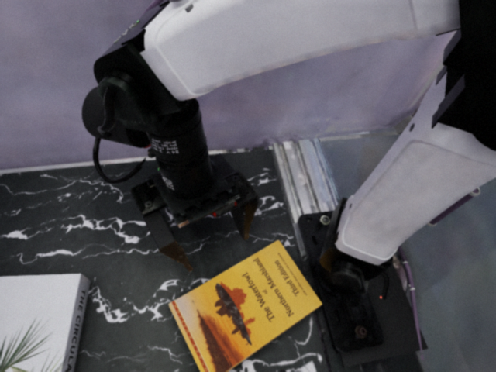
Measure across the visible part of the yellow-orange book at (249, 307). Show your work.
Actual span ≈ 17.5 cm
Edge pixels: (187, 344), (303, 276)
Span in pixels = sqrt((303 - 187)^2 + (344 - 276)^2) = 134 px
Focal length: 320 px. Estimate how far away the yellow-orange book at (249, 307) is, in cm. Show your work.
Depth = focal length * actual span / span in pixels = 320 * 17.5 / 134 = 41.8 cm
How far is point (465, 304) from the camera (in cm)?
46.5
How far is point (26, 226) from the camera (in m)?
0.47
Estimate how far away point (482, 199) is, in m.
0.57
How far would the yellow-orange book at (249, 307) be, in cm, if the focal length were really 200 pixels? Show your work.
Depth = focal length * actual span / span in pixels = 200 * 17.5 / 134 = 26.1 cm
